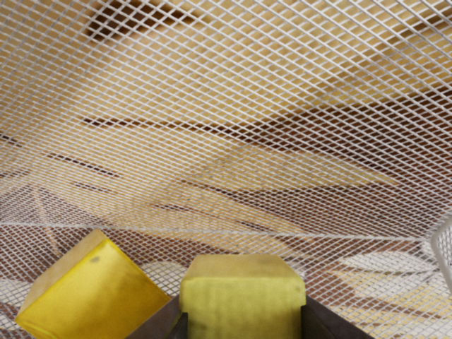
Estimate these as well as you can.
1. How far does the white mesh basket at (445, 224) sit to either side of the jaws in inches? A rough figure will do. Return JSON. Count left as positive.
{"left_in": -3}
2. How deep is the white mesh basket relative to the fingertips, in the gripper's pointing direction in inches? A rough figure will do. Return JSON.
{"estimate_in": 1}
